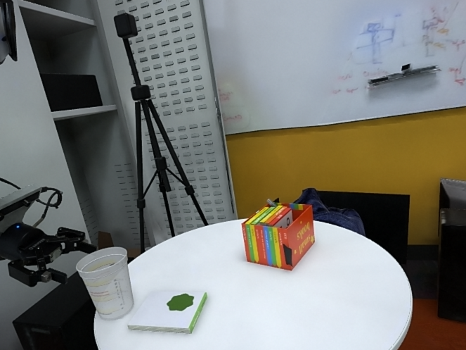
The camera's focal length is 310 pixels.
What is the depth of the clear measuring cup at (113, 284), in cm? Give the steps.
True size ≈ 13.5 cm
Edge pixels: (96, 250), (127, 313)
Size in pixels = √((127 - 96)² + (313 - 250)²) = 70 px
Depth = focal length · true size / size in pixels = 310 · 13.5 / 70 = 59.8 cm
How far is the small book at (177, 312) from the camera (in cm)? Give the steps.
True size ≈ 12.1 cm
Edge pixels: (136, 311), (200, 313)
Size in pixels = √((200 - 136)² + (313 - 311)²) = 64 px
Depth = focal length · true size / size in pixels = 310 · 12.1 / 64 = 58.6 cm
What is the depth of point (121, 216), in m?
2.14
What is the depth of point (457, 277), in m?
1.30
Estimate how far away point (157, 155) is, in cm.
121.3
